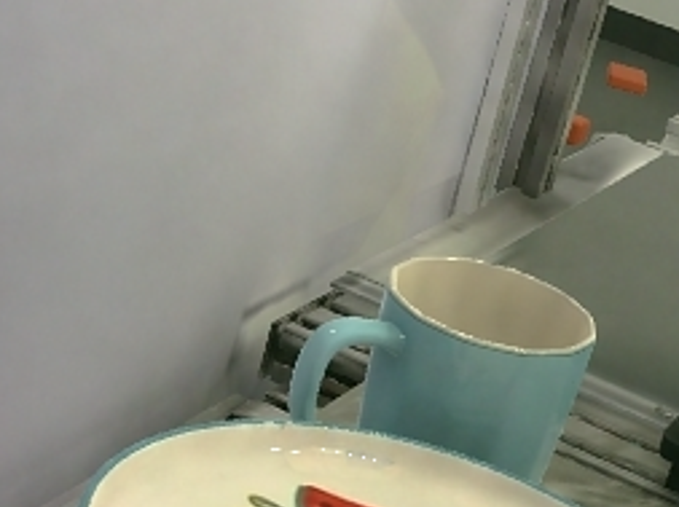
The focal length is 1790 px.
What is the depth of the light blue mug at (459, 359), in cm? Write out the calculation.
Physical size: about 10.1 cm
Opposite edges: (324, 324), (576, 390)
Apparent size = sqrt((576 - 324)^2 + (390 - 324)^2) = 260 px
Distance = focal length * physical size / apparent size = 1790 * 10.1 / 260 = 69.5 cm
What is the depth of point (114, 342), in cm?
77.2
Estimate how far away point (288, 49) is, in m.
0.82
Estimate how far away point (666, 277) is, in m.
1.09
